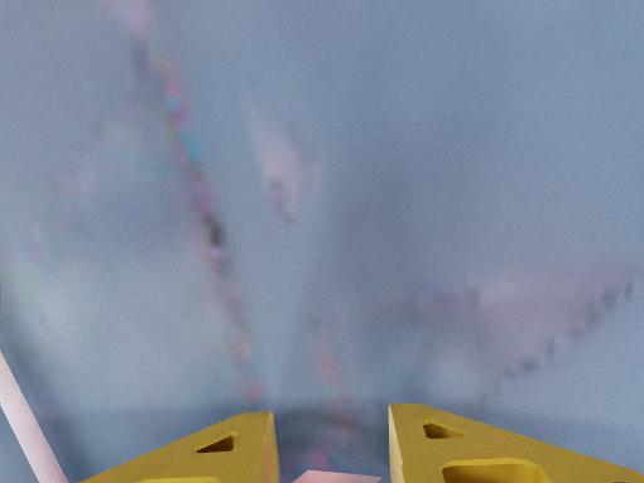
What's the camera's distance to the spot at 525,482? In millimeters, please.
around 70 mm
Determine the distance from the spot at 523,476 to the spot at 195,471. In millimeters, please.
around 37 mm
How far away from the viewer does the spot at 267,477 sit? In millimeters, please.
around 80 mm
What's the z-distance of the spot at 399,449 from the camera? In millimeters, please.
around 74 mm
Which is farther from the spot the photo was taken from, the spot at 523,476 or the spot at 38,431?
the spot at 38,431
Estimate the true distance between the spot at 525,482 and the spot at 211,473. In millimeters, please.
around 35 mm
